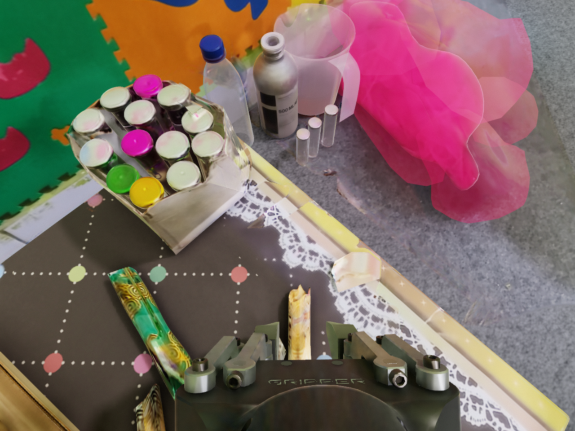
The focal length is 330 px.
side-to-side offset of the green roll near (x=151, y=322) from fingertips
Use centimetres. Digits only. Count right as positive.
-11.0
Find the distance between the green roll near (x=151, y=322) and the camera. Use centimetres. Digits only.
24.0
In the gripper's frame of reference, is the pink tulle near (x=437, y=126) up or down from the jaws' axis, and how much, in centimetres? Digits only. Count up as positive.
22.4
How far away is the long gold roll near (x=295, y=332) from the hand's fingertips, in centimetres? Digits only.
1.9
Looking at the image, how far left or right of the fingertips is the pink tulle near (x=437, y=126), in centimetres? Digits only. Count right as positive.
21.4
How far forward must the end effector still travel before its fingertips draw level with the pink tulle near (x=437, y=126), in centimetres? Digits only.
25.9
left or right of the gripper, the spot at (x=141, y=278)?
left
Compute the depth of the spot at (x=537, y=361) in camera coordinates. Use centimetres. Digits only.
47.1
